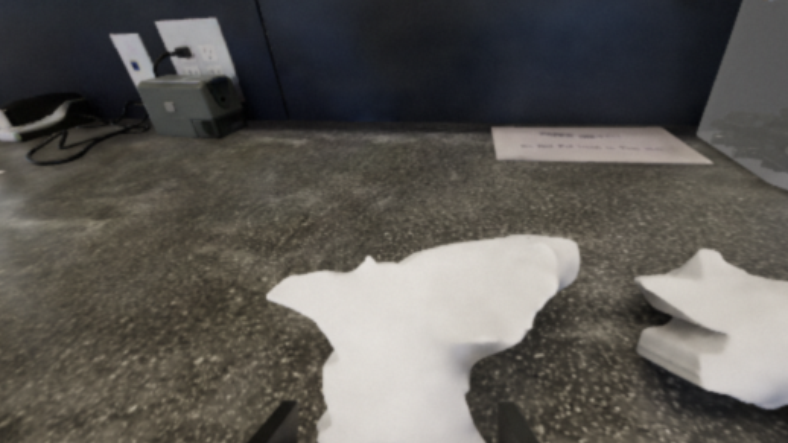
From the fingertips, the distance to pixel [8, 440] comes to 22.9 centimetres.
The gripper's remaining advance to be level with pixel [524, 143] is 31.2 centimetres.
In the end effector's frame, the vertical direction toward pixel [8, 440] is down.
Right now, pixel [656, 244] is 27.3 centimetres from the gripper tips.
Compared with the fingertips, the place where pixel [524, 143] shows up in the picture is higher.
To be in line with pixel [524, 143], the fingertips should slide 17.7 centimetres right.
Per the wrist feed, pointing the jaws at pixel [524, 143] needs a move up.
